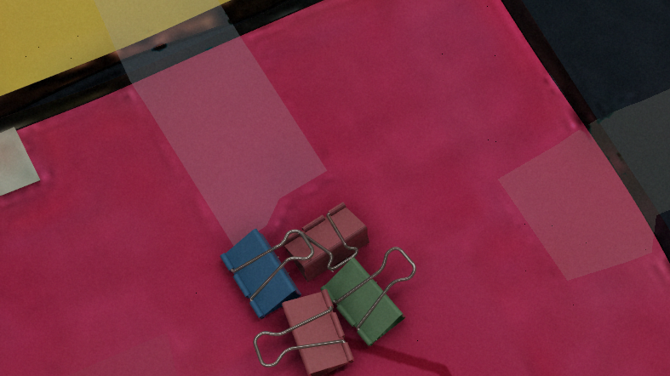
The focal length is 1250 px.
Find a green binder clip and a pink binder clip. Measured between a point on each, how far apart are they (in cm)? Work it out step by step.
Green binder clip: at (369, 322), depth ~ 51.9 cm
Pink binder clip: at (340, 232), depth ~ 52.7 cm
Offset in the image plane ~ 3.9 cm
Depth offset = 52.7 - 51.9 = 0.8 cm
Straight-line distance = sqrt(offset in the image plane**2 + depth offset**2) = sqrt(3.9**2 + 0.8**2) = 4.0 cm
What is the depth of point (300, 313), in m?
0.511
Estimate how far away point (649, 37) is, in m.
0.596
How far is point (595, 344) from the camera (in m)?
0.534
